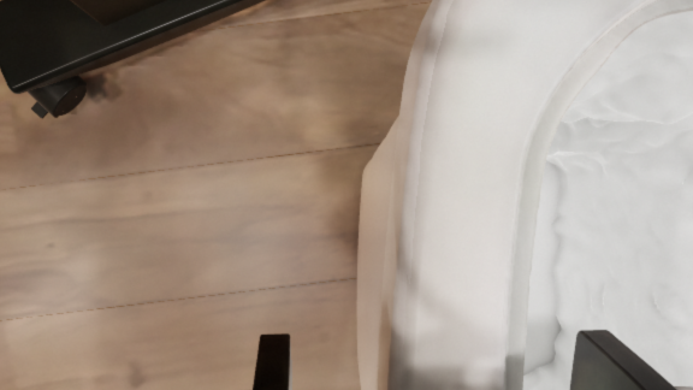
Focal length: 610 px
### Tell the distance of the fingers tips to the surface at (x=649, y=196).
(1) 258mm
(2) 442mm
(2)

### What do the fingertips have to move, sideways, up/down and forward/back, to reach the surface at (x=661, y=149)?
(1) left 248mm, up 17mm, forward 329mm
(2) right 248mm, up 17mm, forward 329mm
(2)

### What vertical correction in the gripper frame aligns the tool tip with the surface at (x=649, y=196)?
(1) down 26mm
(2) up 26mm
(1)

